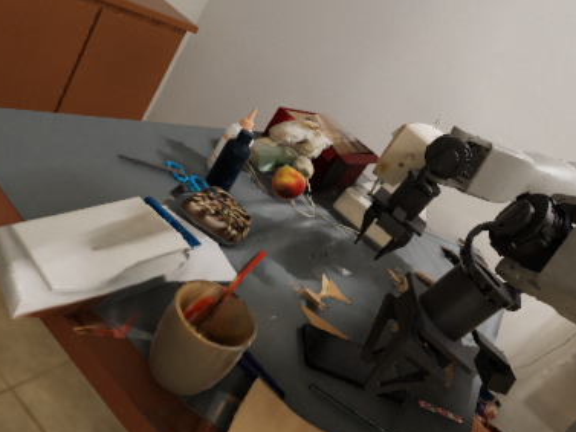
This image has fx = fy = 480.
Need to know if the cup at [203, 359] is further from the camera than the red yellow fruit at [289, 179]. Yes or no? no
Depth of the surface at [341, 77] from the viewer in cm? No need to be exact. Depth: 229 centimeters.
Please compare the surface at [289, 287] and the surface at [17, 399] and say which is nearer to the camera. the surface at [289, 287]
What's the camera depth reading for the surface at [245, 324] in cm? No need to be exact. The camera is 50 centimeters from the surface at [245, 324].
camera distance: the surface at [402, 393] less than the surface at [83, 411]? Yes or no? yes
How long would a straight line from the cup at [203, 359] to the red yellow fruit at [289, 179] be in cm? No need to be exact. Looks like 60 centimeters.
